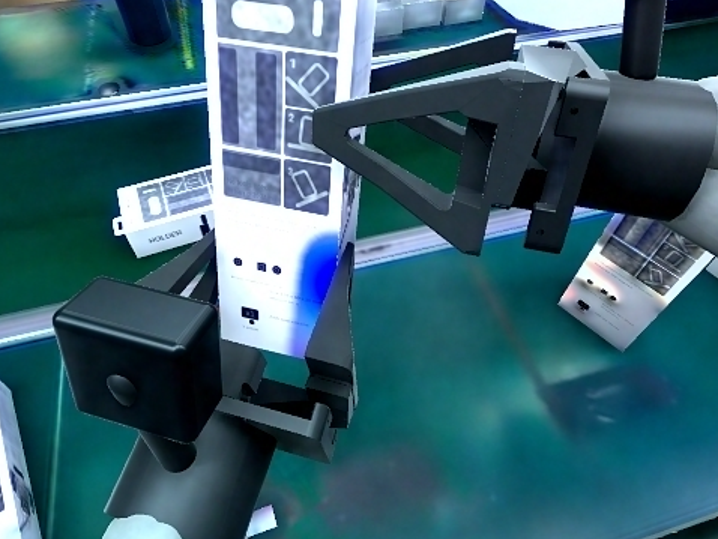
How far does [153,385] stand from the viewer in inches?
5.97

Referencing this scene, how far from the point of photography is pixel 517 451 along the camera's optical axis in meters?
0.438

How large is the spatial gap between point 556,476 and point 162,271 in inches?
13.53

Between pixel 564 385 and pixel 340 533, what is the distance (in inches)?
8.83

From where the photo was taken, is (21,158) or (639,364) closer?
(639,364)

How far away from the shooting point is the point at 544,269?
54.2 cm

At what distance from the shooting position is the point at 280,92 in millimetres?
223

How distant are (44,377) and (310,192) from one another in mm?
361

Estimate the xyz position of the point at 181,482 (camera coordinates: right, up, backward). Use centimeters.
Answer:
(-6.7, -7.9, -20.5)

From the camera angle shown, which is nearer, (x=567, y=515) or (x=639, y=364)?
(x=567, y=515)

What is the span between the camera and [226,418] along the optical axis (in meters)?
0.217

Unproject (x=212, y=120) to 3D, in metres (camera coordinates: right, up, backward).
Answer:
(-0.066, 0.067, -0.237)

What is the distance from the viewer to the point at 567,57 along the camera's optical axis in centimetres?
20.2

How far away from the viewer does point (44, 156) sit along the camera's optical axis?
63.8 centimetres

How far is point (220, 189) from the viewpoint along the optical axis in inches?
10.04

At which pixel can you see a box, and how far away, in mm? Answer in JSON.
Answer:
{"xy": [457, 9], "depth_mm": 791}

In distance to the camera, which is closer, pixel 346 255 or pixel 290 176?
pixel 290 176

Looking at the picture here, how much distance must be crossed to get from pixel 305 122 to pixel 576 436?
0.358 m
